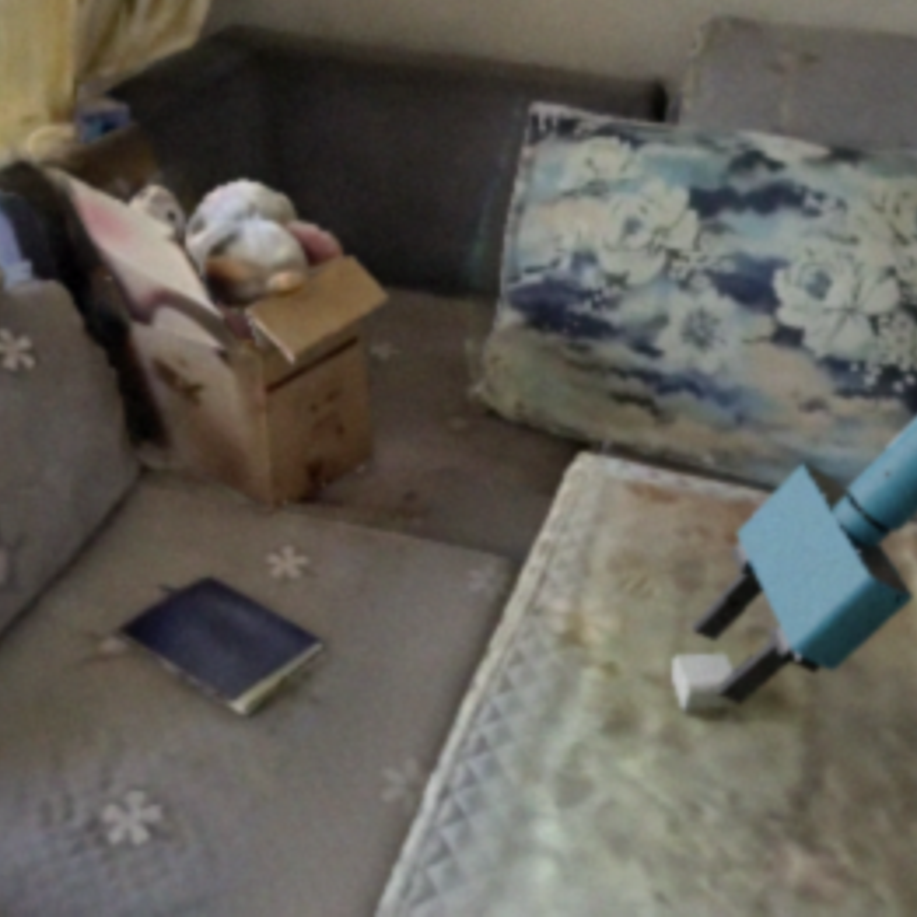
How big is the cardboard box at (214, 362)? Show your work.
Physical size ≈ 44.5 cm
Edge pixels: (209, 475), (224, 186)
Size in the image = √((224 - 209)² + (475 - 186)²) = 289 px
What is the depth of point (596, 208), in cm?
183.7
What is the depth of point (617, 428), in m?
1.774
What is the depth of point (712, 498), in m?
1.165
